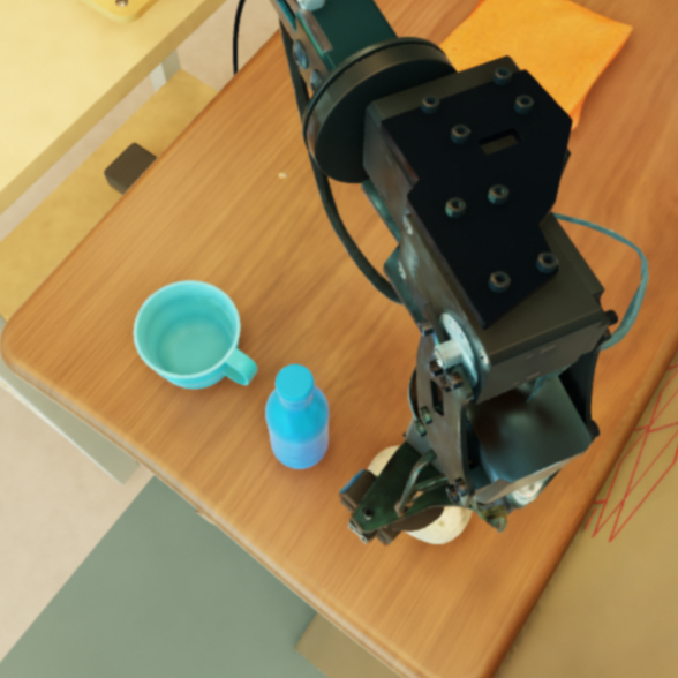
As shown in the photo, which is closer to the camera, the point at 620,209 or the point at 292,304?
the point at 292,304

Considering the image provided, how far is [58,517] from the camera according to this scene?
43.89 inches

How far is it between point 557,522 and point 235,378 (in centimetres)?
19.7

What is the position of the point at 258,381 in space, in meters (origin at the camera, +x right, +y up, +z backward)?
(-0.047, -0.025, -0.462)

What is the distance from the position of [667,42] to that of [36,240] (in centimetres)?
88.0

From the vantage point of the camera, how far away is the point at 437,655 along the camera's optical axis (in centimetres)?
40.7

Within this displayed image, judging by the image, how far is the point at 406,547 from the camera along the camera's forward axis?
427mm

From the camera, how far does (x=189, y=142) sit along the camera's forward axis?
1.722ft

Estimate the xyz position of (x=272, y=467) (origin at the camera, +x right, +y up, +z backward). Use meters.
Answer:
(-0.038, -0.073, -0.442)

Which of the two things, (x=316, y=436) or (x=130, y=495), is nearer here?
(x=316, y=436)

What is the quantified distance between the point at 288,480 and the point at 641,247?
26.9cm

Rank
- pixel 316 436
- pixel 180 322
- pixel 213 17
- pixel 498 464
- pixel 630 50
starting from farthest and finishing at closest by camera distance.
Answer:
pixel 213 17 > pixel 630 50 > pixel 180 322 > pixel 316 436 > pixel 498 464

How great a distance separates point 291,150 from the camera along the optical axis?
1.720 feet

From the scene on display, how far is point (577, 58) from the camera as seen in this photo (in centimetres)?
54.5

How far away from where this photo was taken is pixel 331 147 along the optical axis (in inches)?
8.88

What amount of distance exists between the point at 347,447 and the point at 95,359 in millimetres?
160

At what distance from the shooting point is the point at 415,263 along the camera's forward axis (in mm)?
206
